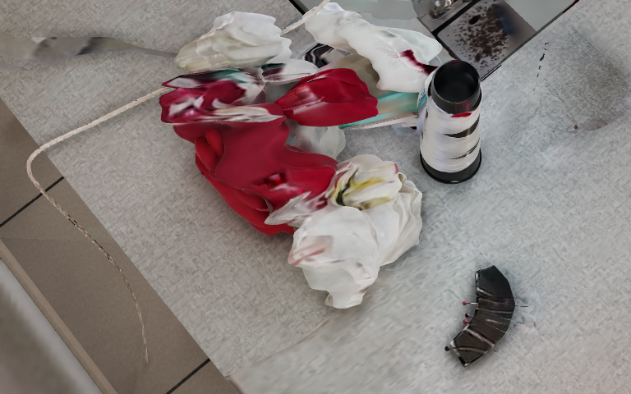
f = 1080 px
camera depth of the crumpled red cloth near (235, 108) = 0.79m
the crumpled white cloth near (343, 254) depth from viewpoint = 0.75m
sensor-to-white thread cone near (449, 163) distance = 0.81m
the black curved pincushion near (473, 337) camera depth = 0.80m
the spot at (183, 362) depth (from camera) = 1.59m
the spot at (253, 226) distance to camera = 0.83m
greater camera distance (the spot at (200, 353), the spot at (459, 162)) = the spot at (200, 353)
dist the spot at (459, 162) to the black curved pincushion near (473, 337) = 0.13m
